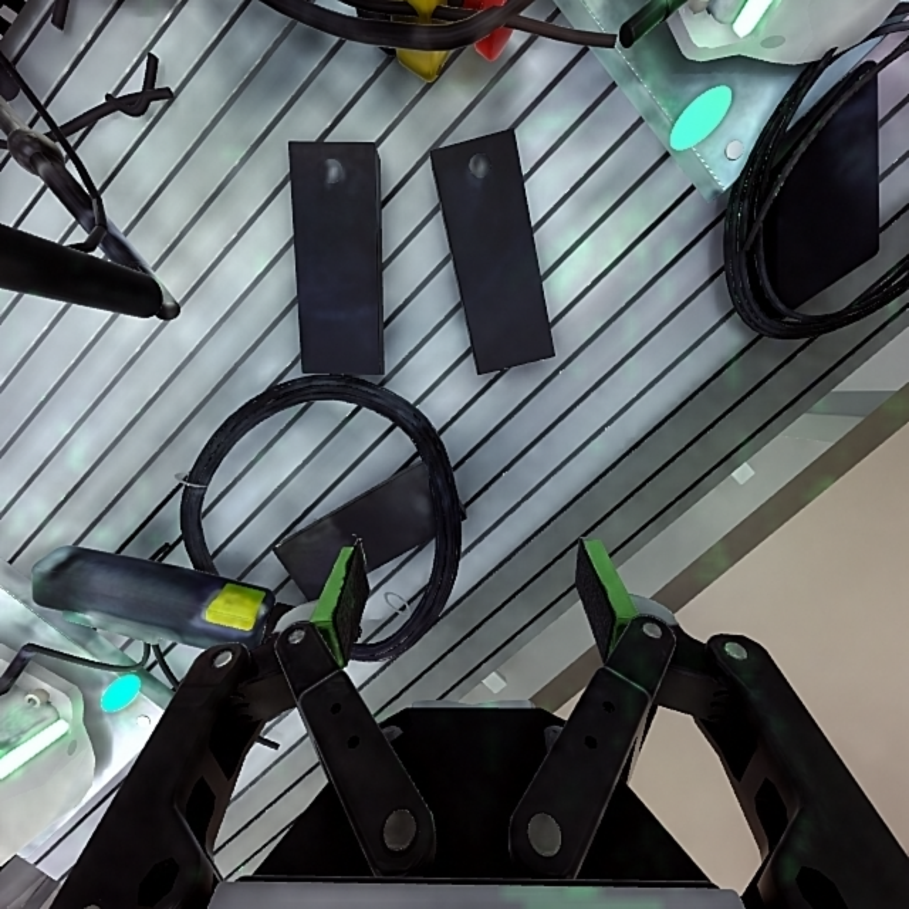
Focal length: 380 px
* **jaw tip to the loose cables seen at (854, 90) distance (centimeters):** 32
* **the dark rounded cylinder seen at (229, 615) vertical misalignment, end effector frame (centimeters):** down by 12
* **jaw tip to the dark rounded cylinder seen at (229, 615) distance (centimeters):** 22
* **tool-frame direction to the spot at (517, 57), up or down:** up
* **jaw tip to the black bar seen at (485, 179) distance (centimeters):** 24
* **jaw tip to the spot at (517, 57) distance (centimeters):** 33
